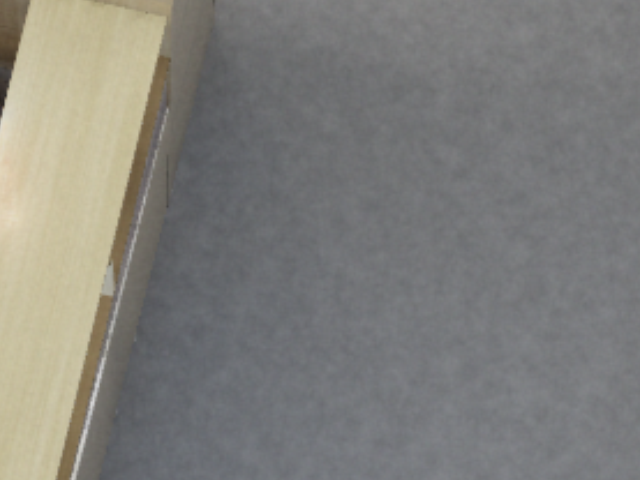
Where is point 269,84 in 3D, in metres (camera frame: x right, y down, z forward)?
(-0.078, -0.241, 4.419)

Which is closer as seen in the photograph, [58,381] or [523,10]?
[58,381]

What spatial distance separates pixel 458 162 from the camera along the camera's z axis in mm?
4410

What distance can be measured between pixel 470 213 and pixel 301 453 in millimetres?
454

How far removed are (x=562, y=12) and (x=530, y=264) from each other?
0.405 m

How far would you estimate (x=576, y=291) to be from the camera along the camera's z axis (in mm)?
4378

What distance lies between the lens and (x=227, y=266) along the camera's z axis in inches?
171.47

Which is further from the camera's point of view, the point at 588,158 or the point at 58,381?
the point at 588,158

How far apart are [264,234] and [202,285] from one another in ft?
0.407

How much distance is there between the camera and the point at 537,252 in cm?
438.7

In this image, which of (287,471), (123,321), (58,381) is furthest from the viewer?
(287,471)

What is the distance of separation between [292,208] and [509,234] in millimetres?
335

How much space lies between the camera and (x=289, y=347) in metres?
4.335

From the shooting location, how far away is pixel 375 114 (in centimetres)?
441.9

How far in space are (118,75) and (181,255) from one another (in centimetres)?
102.4

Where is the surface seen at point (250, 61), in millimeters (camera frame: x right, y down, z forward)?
(-107, -277, 4426)

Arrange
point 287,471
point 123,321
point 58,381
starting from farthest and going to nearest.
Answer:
point 287,471
point 123,321
point 58,381

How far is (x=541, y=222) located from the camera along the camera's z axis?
4.397 meters

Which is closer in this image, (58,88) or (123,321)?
(58,88)

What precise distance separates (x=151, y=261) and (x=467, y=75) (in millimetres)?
581

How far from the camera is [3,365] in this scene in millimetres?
3277

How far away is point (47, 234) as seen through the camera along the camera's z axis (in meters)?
3.311

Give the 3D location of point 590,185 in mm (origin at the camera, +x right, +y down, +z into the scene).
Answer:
(415, -83, 4414)
